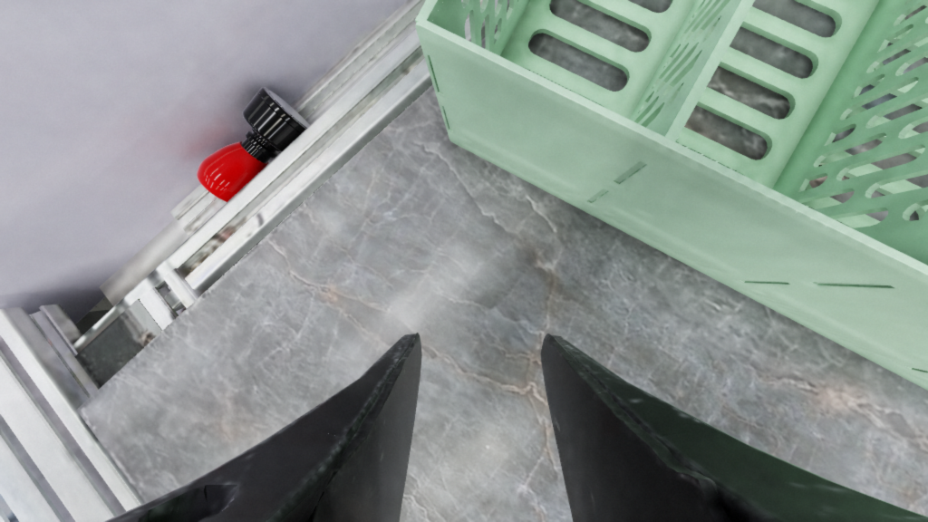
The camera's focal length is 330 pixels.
Question: Measure how far the spot at pixel <505, 76> is from the gripper's fingertips.
A. 7.8 centimeters
B. 12.6 centimeters
C. 33.0 centimeters
D. 20.4 centimeters
Answer: A

Question: please estimate depth for the green file rack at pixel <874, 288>
A. 6.4 centimeters
B. 2.4 centimeters
C. 3.9 centimeters
D. 10.4 centimeters
Answer: D

Question: From the jaws, how far left or right is the spot at pixel <646, 183>?
A. 5.9 centimeters to the left
B. 5.9 centimeters to the right
Answer: B

Question: Question for the scene: gripper goes 2.7 centimeters ahead in its facing direction — is the spot at pixel <526, 132> still beyond it?
A. No
B. Yes
Answer: B

Question: I'm aiming for the green file rack: left or right from here?
A. left
B. right
Answer: B

Question: gripper pushed 9.6 centimeters where it points... still short of the spot at pixel <646, 183>?
A. No
B. Yes
Answer: A

